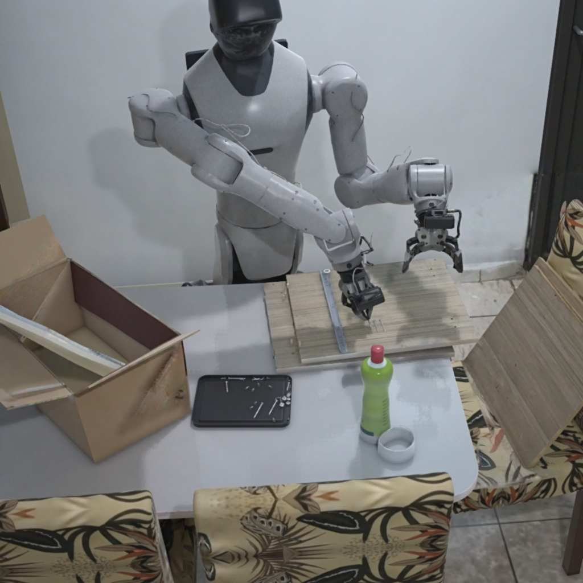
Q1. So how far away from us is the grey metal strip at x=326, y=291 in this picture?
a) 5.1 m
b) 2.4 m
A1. b

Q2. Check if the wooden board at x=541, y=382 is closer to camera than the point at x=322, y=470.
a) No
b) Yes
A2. a

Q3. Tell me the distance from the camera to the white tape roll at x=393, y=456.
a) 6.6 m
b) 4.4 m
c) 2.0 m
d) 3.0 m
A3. c

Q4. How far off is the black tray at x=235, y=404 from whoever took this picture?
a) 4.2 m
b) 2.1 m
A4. b

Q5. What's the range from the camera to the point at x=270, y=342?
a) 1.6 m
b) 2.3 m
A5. b

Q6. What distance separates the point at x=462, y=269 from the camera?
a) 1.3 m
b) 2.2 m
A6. b

